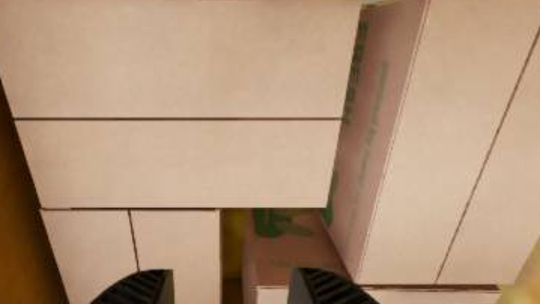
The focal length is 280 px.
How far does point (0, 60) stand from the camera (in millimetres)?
123

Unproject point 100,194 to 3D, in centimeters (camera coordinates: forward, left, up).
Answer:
(15.5, 10.3, -2.6)

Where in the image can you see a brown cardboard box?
(268, 66)

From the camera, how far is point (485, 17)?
15.4 centimetres

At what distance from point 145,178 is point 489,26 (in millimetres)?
188

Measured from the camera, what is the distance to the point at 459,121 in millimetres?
172

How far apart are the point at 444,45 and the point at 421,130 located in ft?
0.137

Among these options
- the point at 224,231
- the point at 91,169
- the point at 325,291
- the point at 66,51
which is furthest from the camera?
the point at 224,231

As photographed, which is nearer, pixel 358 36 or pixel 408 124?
pixel 408 124

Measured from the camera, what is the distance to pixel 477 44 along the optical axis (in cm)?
15.8

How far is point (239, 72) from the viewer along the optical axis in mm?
144

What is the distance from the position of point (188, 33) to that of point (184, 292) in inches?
6.64

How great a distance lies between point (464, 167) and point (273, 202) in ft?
0.362

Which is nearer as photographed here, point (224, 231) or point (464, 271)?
point (464, 271)

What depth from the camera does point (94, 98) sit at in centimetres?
13.7

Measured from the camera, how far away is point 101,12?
0.410ft

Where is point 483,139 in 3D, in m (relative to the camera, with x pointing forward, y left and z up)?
(0.178, -0.114, 0.006)

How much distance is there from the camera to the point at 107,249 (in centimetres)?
16.9
